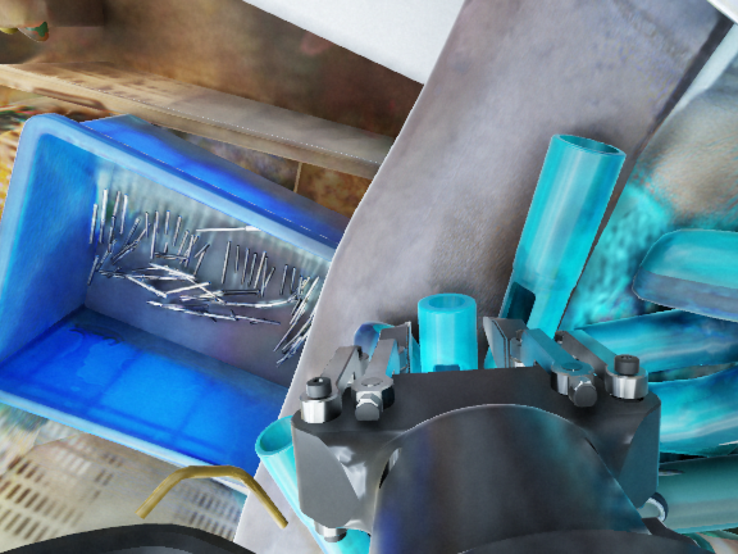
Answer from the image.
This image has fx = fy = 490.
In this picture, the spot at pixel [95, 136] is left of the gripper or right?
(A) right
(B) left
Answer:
B
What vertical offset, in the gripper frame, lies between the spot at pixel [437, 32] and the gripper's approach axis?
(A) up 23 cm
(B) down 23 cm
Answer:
A
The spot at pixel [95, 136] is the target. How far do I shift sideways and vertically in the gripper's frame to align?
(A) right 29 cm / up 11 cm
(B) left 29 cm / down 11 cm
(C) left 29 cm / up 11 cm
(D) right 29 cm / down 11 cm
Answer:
C
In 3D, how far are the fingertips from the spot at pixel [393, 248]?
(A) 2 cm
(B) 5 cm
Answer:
B
